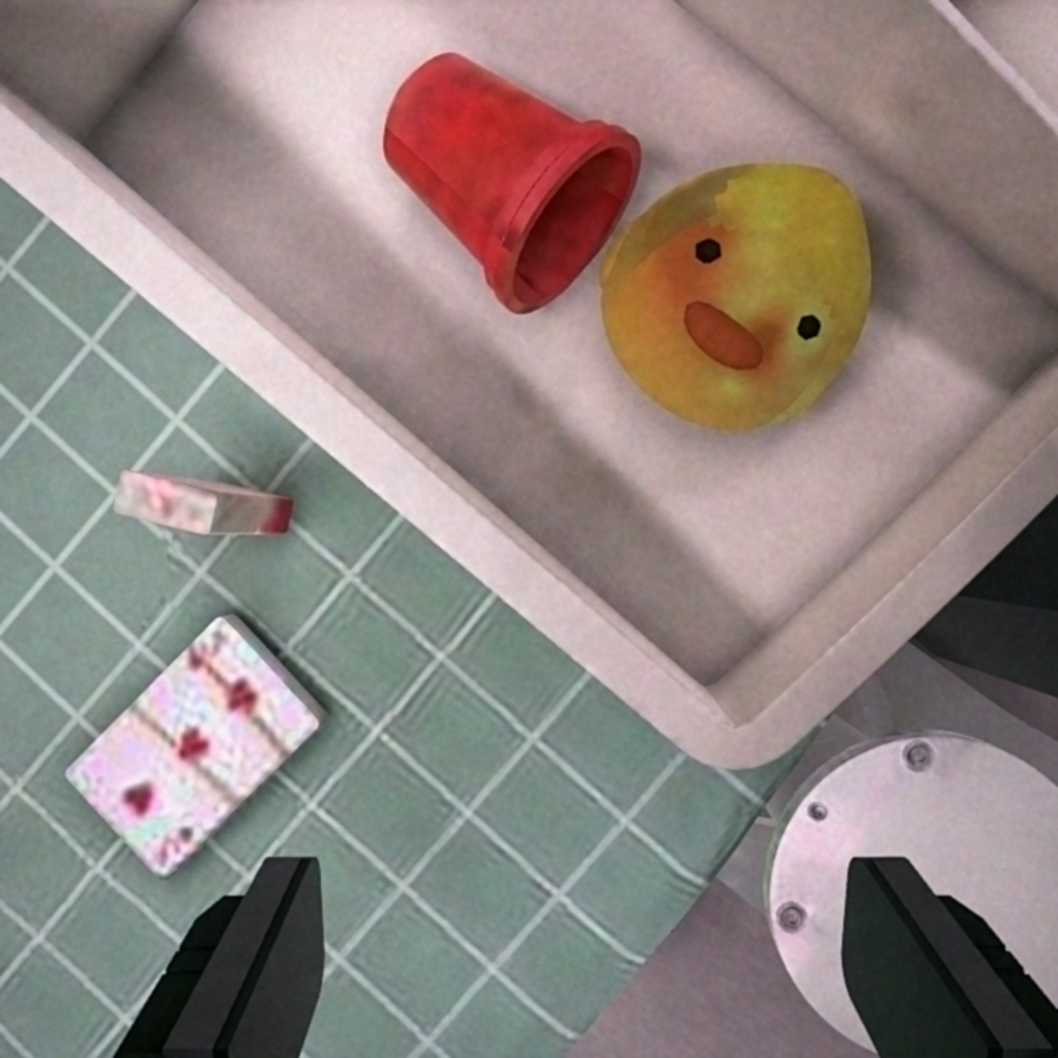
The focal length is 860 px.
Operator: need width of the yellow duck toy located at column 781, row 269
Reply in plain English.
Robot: Something like 3.5 centimetres.
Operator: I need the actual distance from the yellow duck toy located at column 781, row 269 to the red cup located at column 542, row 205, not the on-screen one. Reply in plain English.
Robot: Close to 3.2 centimetres.
